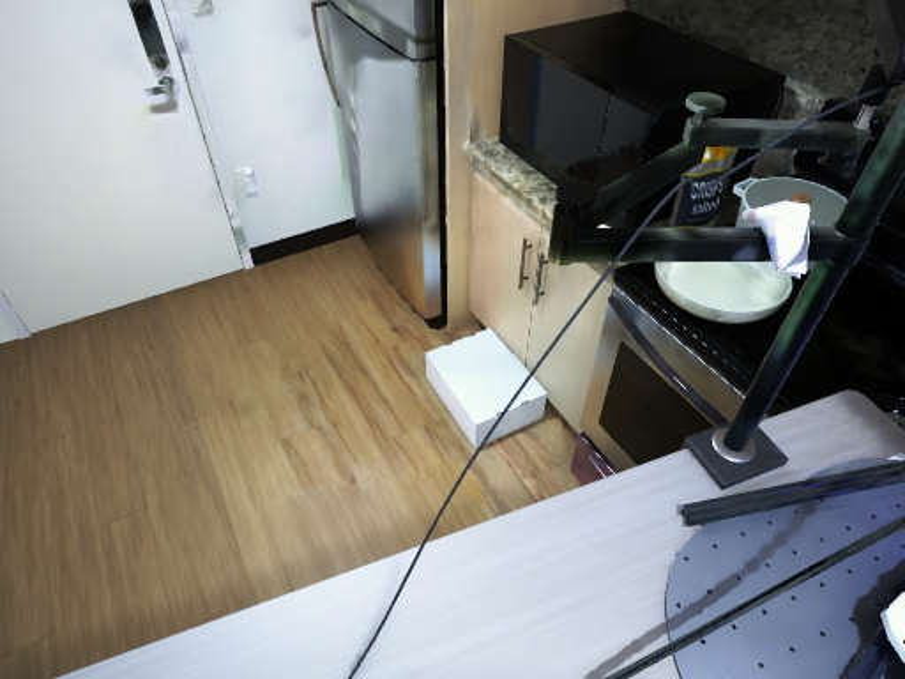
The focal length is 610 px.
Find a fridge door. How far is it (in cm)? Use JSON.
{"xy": [384, 85], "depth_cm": 202.1}
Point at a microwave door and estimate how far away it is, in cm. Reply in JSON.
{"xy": [566, 108], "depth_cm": 164.3}
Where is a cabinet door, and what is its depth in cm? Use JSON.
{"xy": [499, 287], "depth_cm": 223.0}
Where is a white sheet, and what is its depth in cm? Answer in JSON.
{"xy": [787, 253], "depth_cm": 52.7}
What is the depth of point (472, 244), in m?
2.304
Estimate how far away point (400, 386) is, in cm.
238.4
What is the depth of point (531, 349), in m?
2.180
